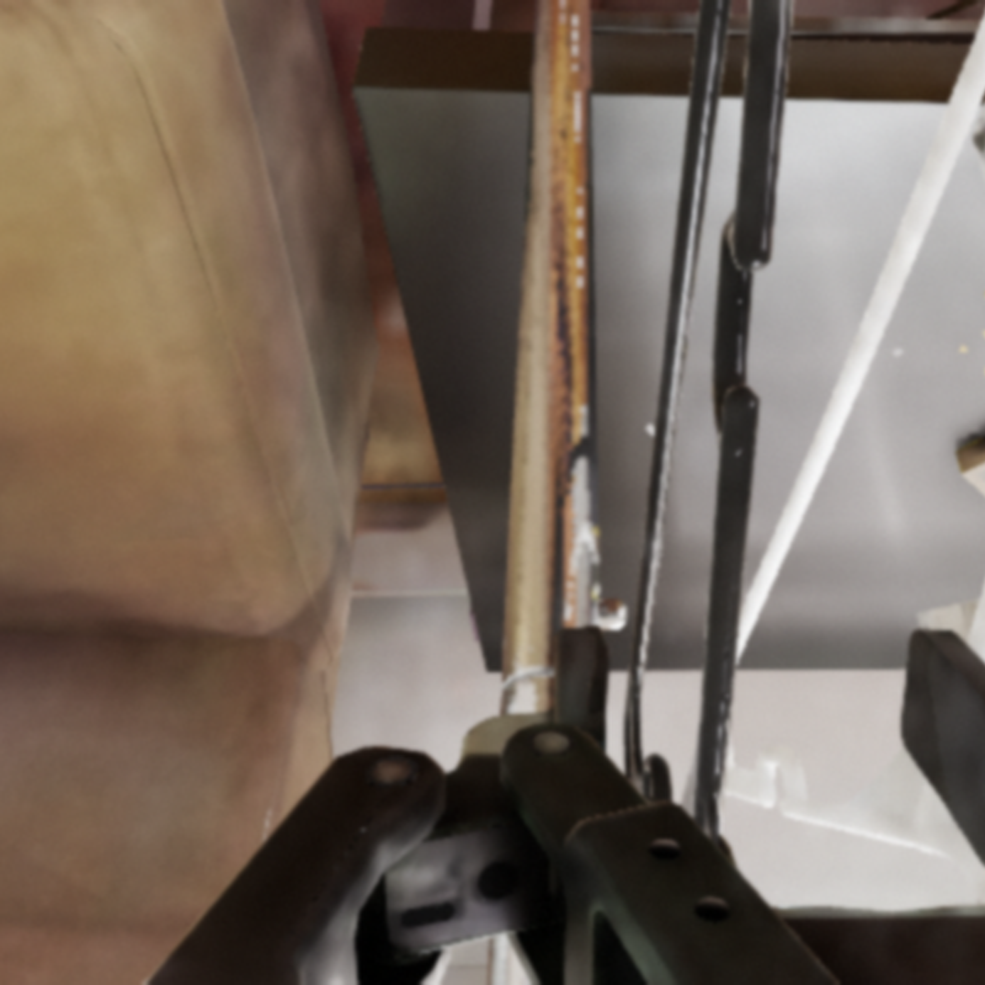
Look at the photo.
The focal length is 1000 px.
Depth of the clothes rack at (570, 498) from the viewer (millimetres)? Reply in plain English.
Its depth is about 269 millimetres.

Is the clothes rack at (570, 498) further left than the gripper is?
Yes.

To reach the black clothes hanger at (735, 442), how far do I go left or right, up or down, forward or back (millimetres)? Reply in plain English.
1 millimetre to the left, 37 millimetres up and 19 millimetres forward in the hand's frame.

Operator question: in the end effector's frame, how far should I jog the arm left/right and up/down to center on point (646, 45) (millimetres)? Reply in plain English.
In the gripper's frame, pointing the fingers straight at point (646, 45) calls for a shift of 7 millimetres right and 154 millimetres up.

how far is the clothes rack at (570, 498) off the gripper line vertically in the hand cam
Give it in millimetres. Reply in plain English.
Move 3 millimetres up.

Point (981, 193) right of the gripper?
Yes.

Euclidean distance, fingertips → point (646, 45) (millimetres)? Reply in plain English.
Around 371 millimetres to point (646, 45).

